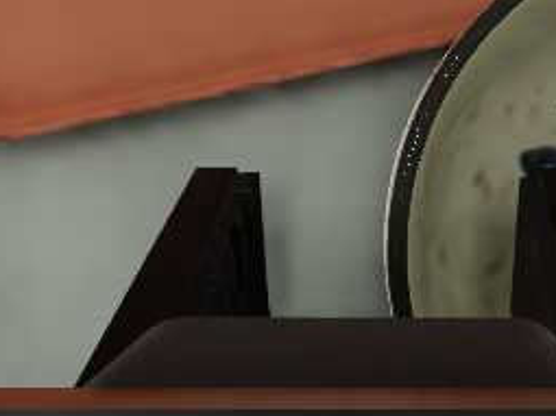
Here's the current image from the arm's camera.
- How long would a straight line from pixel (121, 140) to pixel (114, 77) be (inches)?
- 0.6 inches
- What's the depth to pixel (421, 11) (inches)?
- 7.1 inches
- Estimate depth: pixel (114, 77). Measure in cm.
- 17.9 centimeters
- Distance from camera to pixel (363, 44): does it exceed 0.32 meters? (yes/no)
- no
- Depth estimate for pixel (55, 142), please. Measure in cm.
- 18.3 centimeters
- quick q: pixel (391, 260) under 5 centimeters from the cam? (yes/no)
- no
